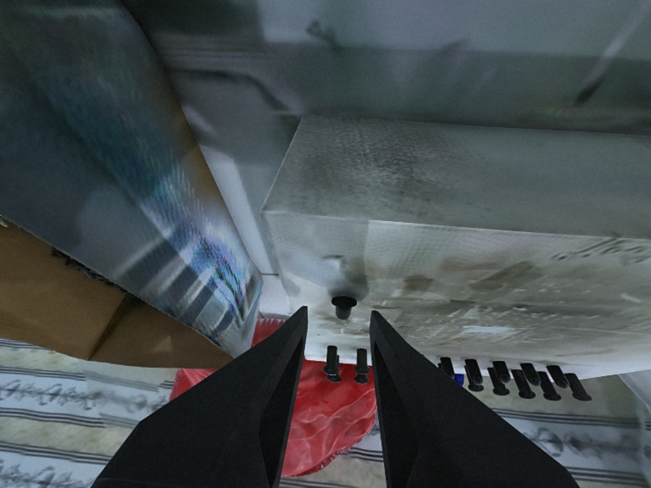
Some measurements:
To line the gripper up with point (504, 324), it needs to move one hundred four millimetres to the right.
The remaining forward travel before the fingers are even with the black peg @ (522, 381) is fifty-eight millimetres.
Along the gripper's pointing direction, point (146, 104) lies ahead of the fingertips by forty-three millimetres.
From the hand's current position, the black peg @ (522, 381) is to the right.
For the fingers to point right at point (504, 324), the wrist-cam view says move down.
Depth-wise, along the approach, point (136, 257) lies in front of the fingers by eight millimetres.
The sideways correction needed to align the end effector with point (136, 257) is one hundred fifteen millimetres to the left.
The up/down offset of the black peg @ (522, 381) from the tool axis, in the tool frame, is one hundred twenty-two millimetres down.
